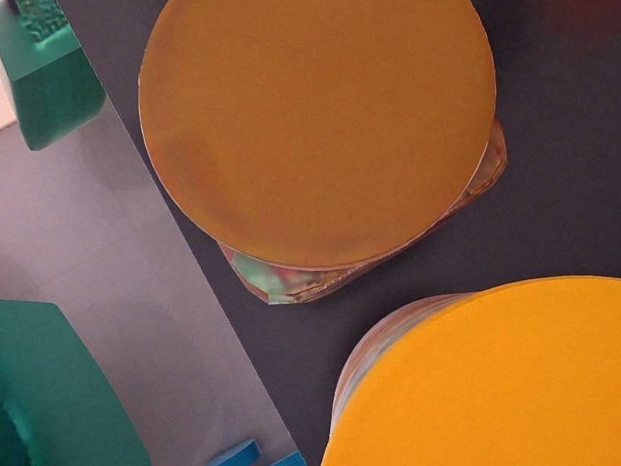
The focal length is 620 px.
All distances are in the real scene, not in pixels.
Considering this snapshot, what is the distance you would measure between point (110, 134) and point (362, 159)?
3.258ft

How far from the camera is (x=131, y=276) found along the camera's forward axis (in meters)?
1.022

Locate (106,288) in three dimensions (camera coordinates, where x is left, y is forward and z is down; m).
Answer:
(0.338, 1.022, 0.091)

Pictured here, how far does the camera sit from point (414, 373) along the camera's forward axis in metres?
0.116

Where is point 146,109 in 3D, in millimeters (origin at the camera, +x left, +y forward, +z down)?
(36, 138, -27)

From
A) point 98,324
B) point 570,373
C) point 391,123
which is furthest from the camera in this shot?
point 98,324

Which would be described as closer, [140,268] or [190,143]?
[190,143]

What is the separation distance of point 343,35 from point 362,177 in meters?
0.032

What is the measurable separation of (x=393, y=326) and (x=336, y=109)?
0.071m

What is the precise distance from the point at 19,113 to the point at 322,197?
0.766m

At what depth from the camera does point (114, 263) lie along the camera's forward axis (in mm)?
1026

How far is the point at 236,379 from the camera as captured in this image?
3.263 feet

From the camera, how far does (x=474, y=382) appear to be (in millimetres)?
115

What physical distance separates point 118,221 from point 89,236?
0.054 meters

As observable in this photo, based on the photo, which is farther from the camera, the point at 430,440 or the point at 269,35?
the point at 269,35

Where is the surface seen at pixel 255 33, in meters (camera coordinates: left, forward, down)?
(0.012, 0.138, -0.044)

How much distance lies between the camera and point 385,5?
137 mm

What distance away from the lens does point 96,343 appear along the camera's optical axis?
3.324 feet

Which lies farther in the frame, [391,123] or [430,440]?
[391,123]

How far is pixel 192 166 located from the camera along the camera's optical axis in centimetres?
13.6

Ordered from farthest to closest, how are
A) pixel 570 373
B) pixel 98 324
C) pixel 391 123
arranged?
pixel 98 324 > pixel 391 123 > pixel 570 373

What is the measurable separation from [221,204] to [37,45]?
2.406 ft

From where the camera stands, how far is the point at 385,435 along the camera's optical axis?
115 millimetres
